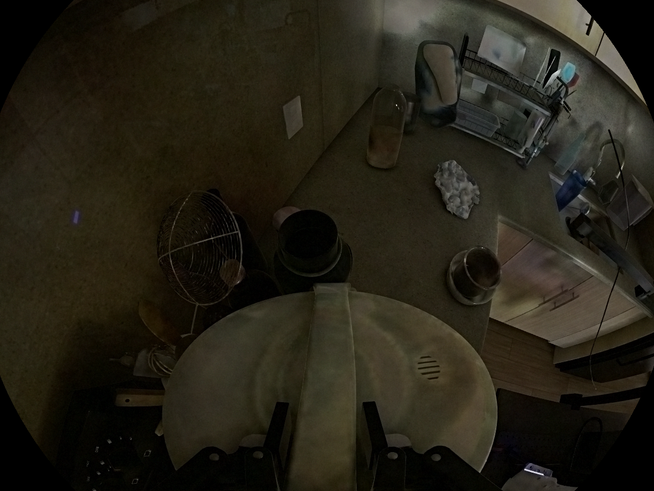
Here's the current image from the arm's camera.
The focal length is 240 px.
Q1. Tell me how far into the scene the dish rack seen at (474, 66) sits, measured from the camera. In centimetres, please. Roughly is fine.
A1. Approx. 67 cm.

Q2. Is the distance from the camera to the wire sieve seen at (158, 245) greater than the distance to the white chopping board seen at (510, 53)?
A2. No.

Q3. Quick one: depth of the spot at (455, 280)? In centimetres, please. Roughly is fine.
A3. Approx. 50 cm.

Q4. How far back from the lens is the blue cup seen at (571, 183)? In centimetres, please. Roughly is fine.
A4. Approx. 60 cm.

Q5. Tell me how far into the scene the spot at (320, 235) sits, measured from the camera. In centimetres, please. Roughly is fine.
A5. Approx. 38 cm.

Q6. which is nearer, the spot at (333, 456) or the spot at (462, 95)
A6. The spot at (333, 456).

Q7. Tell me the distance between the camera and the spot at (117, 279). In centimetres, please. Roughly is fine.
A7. Approx. 24 cm.

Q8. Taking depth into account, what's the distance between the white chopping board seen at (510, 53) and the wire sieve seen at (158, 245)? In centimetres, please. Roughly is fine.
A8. Approx. 122 cm.

